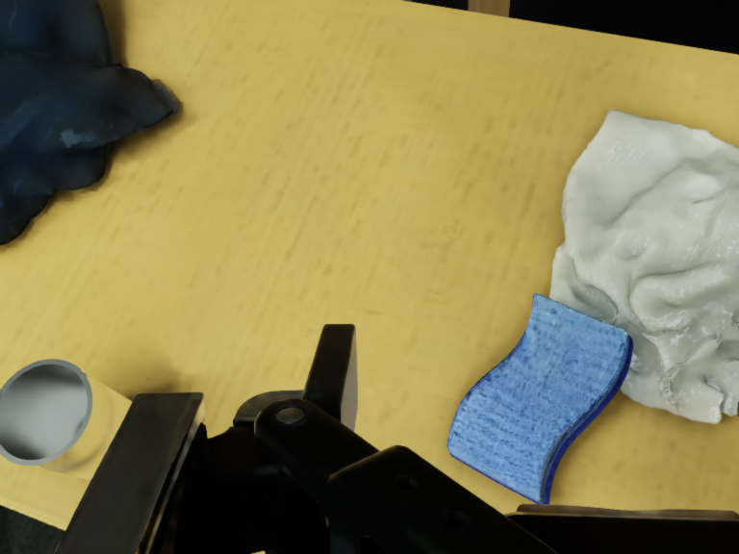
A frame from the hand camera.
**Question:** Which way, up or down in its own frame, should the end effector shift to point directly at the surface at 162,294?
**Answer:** Down

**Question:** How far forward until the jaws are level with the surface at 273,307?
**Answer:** 0.279 metres

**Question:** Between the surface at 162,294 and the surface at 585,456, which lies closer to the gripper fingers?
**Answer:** The surface at 585,456

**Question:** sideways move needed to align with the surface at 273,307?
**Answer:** Left 0.123 metres

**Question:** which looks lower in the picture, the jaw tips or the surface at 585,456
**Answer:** The surface at 585,456

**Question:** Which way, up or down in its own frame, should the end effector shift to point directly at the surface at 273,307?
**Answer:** Down

